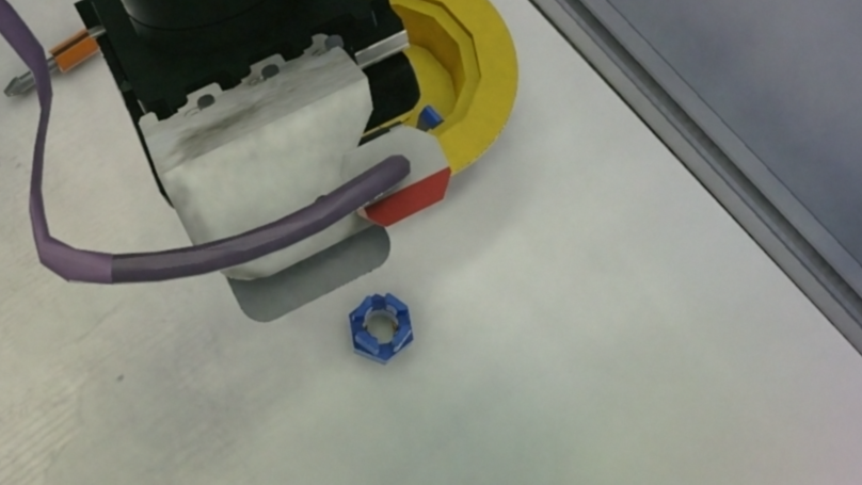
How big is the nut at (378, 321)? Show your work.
True size ≈ 3.4 cm
Edge pixels: (374, 294), (386, 364)
Apparent size = √((386 − 374)² + (364 − 294)²) = 71 px
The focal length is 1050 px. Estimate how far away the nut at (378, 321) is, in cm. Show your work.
Distance from the camera = focal length × true size ÷ apparent size = 1050 × 3.4 ÷ 71 = 50.3 cm
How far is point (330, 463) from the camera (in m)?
0.490
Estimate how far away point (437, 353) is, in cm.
51.1
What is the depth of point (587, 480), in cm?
49.1
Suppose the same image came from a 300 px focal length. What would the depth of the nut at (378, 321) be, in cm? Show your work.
Distance from the camera = focal length × true size ÷ apparent size = 300 × 3.4 ÷ 71 = 14.4 cm
